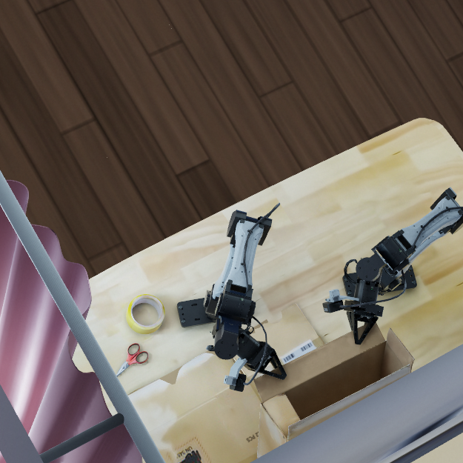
required jaw opening for the yellow tape roll at pixel (144, 299)	10 centimeters
